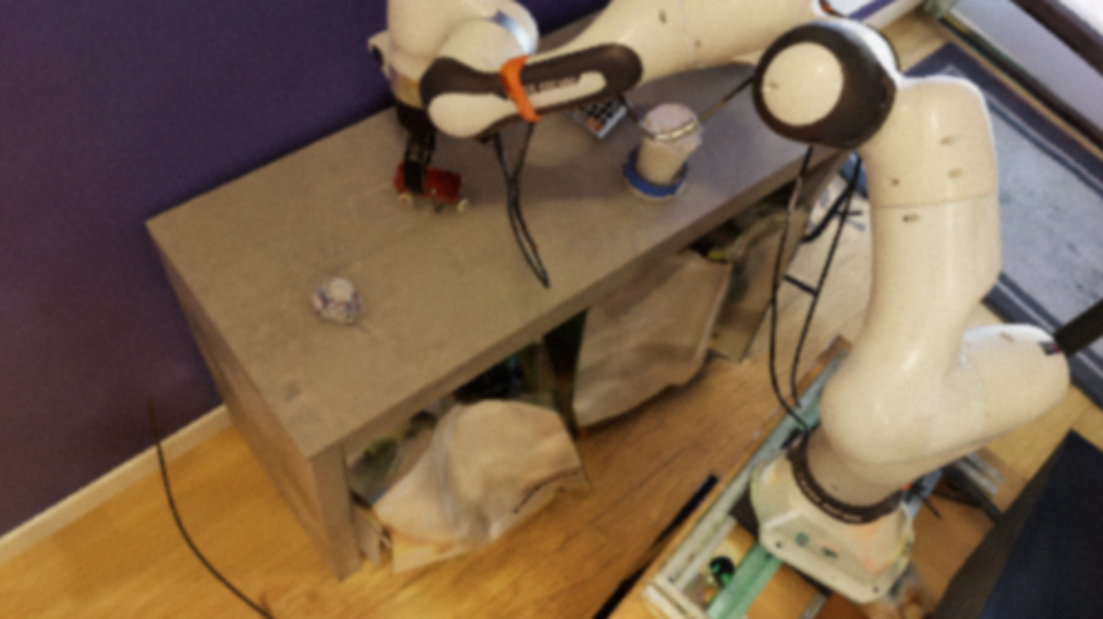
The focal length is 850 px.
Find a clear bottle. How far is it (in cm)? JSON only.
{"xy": [329, 309], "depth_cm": 117.2}
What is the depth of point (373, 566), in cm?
180.2
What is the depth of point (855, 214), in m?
2.386
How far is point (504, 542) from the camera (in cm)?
185.9
